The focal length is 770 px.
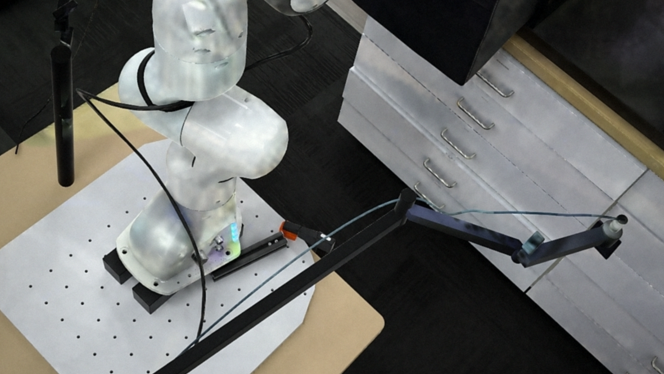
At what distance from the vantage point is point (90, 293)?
1334mm

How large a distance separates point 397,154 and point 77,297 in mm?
1169

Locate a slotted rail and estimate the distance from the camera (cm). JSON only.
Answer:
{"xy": [269, 246], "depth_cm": 140.2}

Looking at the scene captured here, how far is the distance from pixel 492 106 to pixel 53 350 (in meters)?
1.11

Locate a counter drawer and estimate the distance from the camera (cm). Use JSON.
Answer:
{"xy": [473, 150], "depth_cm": 199.3}

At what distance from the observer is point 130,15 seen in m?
2.62

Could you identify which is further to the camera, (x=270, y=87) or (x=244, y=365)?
(x=270, y=87)

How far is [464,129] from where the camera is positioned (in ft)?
6.46

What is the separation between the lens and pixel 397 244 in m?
2.35

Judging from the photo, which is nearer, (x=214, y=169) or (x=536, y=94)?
(x=214, y=169)

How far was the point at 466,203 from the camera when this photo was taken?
2134mm

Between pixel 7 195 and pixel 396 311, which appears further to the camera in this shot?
pixel 396 311

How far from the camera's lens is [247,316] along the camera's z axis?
959 millimetres

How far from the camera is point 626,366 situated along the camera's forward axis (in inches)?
81.31

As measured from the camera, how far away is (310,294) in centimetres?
139.6

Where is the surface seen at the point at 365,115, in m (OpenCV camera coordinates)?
(0.099, -0.209, 2.246)

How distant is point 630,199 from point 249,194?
33.24 inches

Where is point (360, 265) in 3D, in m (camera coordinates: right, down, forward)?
(0.086, 0.235, 2.300)

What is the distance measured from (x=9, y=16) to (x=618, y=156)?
197.3 cm
